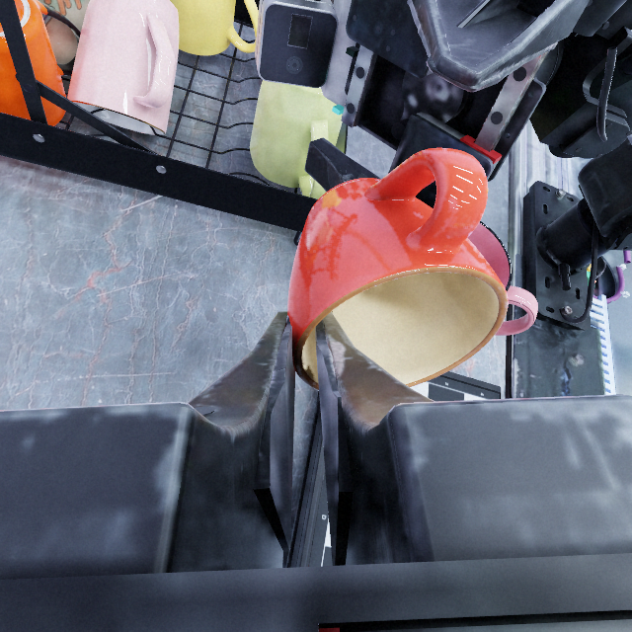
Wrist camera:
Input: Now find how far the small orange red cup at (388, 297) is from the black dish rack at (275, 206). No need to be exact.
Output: 0.26 metres
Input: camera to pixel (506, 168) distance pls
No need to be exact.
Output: 0.61 metres
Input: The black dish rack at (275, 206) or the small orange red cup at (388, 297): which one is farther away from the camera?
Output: The black dish rack
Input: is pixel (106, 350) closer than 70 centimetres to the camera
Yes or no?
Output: Yes
